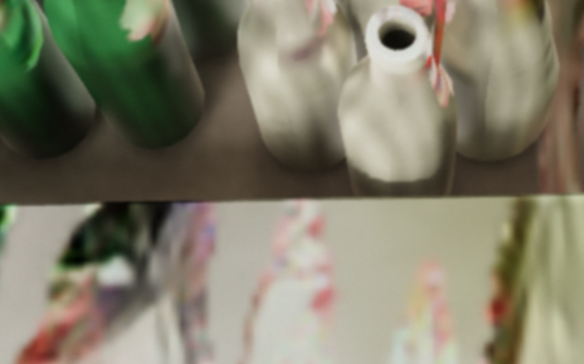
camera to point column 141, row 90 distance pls 77.1 cm
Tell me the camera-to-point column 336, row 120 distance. 78.5 cm
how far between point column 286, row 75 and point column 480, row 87 10.5 cm
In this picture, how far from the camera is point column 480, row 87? 72.0 cm
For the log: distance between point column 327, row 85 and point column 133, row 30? 10.9 cm
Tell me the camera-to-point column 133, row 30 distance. 70.6 cm
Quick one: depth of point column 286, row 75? 71.3 cm
